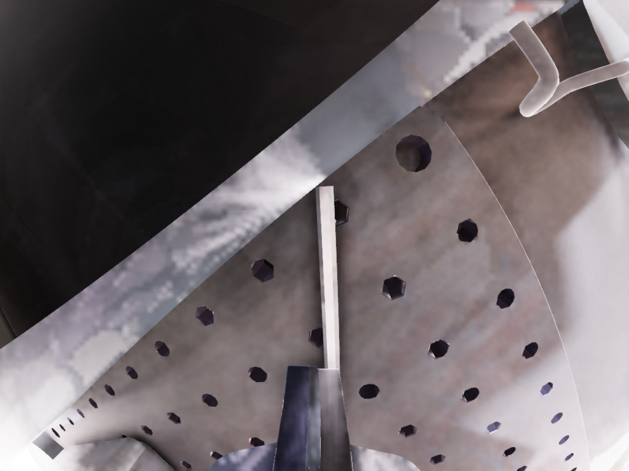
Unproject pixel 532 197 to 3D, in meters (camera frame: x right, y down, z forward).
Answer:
(0.073, -0.013, 0.079)

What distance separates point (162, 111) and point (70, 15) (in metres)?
0.10

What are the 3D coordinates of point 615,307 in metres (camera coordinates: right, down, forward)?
(0.135, 0.032, 0.080)

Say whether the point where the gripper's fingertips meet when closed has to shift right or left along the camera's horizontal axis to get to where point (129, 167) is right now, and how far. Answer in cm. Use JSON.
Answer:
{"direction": "left", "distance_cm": 6.8}

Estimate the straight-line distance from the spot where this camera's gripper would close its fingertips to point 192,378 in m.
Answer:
0.05

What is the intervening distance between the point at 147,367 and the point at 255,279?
6.1 cm

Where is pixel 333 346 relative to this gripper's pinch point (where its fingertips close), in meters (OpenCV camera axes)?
(0.005, -0.011, 0.009)

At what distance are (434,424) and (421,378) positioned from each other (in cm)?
2.4

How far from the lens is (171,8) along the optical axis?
0.08 meters

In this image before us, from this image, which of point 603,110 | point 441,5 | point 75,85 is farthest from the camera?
point 75,85

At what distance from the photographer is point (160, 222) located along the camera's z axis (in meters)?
0.09

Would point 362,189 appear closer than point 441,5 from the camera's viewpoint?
No

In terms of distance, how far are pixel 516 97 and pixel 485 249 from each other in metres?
0.05

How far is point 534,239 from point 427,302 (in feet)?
0.15

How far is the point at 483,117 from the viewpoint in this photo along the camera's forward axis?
77 mm

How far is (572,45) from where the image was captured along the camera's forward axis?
0.07 meters

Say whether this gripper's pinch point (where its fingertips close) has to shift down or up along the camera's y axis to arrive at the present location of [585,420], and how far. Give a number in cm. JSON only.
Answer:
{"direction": "down", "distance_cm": 6.2}

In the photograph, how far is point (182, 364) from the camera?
89 millimetres

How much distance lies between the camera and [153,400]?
95 mm

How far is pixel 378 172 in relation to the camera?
2.84 inches

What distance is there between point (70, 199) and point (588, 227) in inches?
8.37

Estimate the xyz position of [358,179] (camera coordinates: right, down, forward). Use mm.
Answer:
(11, -14, 73)

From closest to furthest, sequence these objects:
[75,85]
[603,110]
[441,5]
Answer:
[441,5] → [603,110] → [75,85]

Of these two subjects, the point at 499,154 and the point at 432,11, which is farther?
the point at 499,154

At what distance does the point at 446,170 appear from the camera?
0.230ft

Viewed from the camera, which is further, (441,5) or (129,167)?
(129,167)

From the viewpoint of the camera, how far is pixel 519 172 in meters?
0.08
